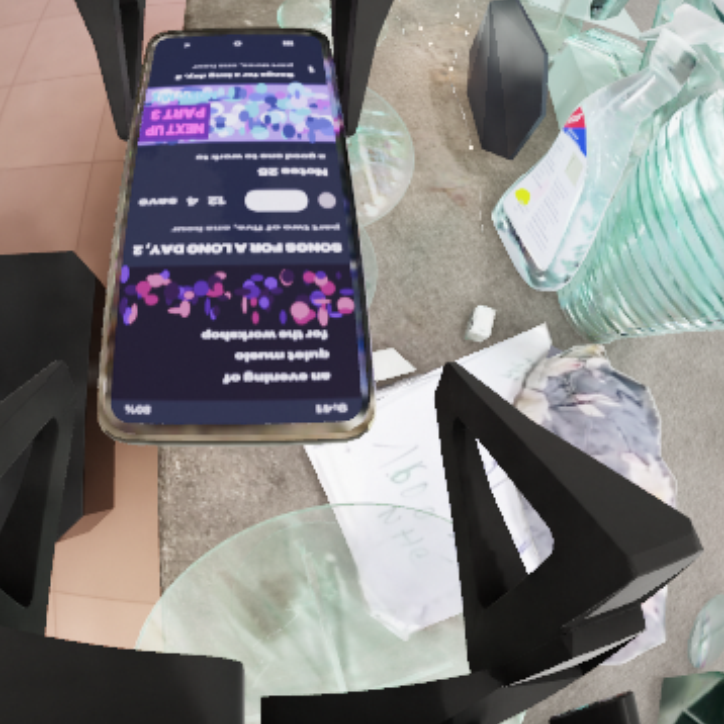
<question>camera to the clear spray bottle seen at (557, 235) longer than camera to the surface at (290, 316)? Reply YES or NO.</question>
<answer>YES</answer>
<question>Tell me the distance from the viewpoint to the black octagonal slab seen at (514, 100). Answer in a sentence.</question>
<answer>It's 377 mm away.</answer>
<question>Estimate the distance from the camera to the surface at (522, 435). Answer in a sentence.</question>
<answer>The depth is 93 mm.</answer>
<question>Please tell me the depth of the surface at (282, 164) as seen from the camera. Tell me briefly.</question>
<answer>Close to 138 mm.</answer>
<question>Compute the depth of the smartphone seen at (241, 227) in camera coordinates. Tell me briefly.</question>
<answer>Roughly 130 mm from the viewpoint.</answer>
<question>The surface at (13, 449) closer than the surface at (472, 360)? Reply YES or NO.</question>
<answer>YES</answer>
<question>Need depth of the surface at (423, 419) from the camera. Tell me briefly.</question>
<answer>Looks like 344 mm.</answer>
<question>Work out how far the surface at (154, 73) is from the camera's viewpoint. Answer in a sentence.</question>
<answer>The camera is 138 mm from the surface at (154, 73).</answer>
